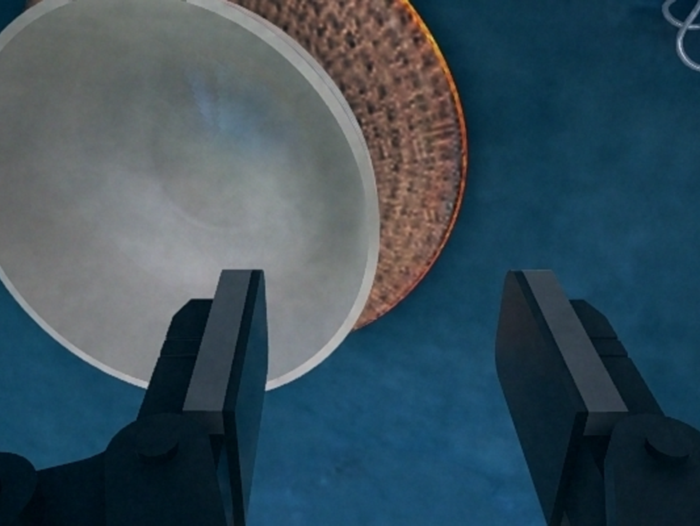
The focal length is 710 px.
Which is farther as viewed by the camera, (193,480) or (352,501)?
(352,501)

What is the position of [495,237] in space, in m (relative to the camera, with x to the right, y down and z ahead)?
(0.049, -0.009, 0.239)

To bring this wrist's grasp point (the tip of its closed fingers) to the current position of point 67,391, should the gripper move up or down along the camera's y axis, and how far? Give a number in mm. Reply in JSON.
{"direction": "down", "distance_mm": 45}

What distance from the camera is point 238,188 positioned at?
0.232 metres

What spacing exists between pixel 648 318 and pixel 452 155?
8.9 cm

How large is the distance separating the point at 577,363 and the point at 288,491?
23.9 cm

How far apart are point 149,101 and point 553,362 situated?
16.7 centimetres

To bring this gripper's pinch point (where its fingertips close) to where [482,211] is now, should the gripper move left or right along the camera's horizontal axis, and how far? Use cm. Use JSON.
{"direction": "right", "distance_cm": 3.8}

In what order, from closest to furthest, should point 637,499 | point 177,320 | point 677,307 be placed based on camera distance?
point 637,499
point 177,320
point 677,307

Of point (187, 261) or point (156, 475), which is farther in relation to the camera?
point (187, 261)

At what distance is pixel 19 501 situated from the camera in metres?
0.075

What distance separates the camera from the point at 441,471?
0.290 metres

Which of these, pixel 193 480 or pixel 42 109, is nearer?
pixel 193 480

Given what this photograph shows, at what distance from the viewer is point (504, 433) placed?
0.276 m

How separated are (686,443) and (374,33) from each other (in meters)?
0.159

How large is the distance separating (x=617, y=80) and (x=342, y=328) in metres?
0.109

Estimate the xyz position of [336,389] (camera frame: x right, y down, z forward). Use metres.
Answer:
(-0.005, 0.050, 0.282)

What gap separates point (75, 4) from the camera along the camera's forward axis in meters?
0.166

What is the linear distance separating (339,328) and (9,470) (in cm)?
11.8

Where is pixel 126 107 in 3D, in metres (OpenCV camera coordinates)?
(-0.070, -0.049, 0.222)

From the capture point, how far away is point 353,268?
199 millimetres

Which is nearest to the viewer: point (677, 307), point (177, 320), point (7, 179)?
point (177, 320)

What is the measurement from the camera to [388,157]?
0.743 ft

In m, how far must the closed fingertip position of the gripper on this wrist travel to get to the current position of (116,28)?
0.127

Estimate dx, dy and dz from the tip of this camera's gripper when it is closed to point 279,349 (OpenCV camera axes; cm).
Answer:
(-2.7, 1.4, 9.1)

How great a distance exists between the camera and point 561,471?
95 millimetres

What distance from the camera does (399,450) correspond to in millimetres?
289
